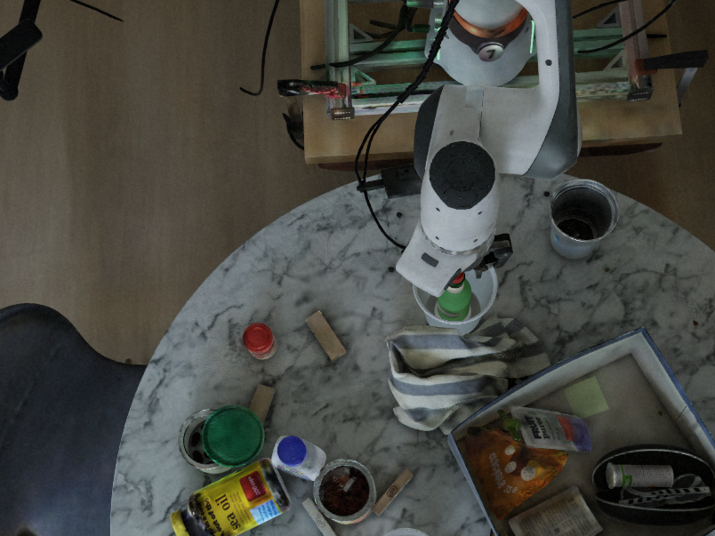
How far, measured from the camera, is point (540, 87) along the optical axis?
1.14 m

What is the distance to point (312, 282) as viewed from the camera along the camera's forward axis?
1.61 meters

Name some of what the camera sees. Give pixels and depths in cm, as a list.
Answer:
- pouch (551, 522): 145.0 cm
- grey cup (583, 205): 157.0 cm
- yellow container (233, 499): 143.9 cm
- orange snack bag (498, 451): 145.0 cm
- green lid (224, 441): 147.7 cm

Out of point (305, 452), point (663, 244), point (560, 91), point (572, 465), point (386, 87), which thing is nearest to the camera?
point (560, 91)

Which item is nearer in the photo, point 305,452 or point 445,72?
point 305,452

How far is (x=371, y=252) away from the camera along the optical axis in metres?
1.62

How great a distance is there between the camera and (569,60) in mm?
1110

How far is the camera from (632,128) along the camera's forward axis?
5.531 feet

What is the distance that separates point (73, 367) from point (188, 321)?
0.32 meters

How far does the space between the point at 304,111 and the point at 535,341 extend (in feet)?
1.76

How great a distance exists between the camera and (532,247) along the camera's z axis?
5.266 ft

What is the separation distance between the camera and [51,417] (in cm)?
179.6

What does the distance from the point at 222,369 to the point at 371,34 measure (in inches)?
24.15

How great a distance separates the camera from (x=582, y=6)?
1.75 metres

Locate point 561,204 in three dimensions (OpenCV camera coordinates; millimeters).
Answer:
(301, -93, 1556)

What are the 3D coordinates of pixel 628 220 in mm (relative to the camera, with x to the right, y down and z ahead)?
(413, -72, 1608)

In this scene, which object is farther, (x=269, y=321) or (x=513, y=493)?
(x=269, y=321)

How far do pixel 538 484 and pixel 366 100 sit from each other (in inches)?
26.02
